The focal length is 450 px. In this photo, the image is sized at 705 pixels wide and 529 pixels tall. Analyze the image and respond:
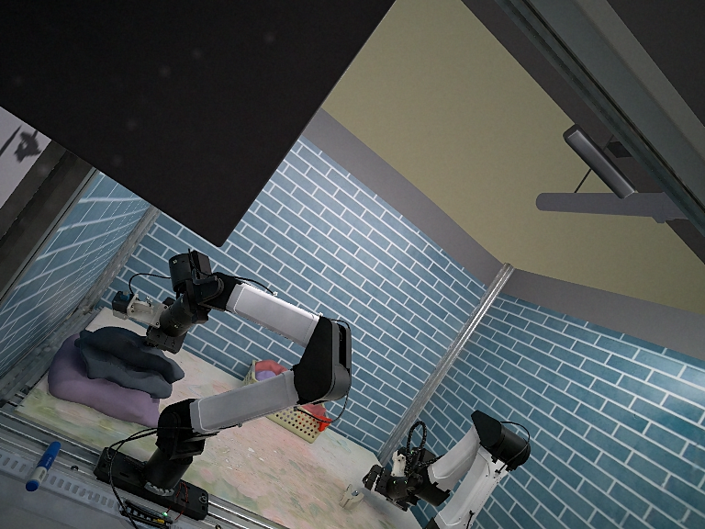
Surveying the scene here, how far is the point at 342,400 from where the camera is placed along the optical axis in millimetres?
1718

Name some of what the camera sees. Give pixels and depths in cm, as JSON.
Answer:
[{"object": "green plastic basket", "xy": [312, 436], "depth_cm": 146.2}, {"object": "blue marker", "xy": [40, 476], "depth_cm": 62.1}]

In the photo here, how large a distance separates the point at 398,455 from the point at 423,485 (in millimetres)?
204

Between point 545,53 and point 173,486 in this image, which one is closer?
point 545,53

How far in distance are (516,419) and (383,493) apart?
476mm

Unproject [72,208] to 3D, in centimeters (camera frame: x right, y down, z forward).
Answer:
(-27.5, -5.5, 44.5)

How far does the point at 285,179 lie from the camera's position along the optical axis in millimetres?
1531

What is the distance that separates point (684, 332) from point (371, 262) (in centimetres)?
94.4

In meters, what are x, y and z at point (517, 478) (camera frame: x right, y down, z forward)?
(0.466, 0.603, 1.285)

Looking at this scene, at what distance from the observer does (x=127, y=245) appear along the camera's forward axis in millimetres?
1389

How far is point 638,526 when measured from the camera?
0.991 m

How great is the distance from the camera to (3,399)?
79.6 centimetres

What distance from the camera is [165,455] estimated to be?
72.9cm

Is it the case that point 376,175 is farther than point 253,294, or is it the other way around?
point 376,175

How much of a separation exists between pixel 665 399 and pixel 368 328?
92.7 centimetres

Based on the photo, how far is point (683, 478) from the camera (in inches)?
38.45

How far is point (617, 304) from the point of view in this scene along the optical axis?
134.6 cm

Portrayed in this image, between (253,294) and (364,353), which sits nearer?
(253,294)
